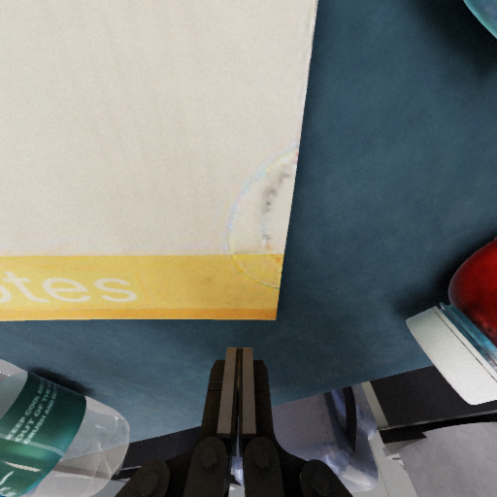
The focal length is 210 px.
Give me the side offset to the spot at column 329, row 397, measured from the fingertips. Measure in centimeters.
right by 14.3 cm
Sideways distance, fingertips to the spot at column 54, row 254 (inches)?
left by 3.3 in
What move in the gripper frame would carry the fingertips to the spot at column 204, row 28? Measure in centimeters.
left by 0.7 cm, up by 13.0 cm and forward by 0.7 cm
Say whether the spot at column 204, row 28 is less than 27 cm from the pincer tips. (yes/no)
yes
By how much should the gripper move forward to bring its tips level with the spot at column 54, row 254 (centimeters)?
1.7 cm
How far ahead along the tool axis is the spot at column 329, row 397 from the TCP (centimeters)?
12.4 cm
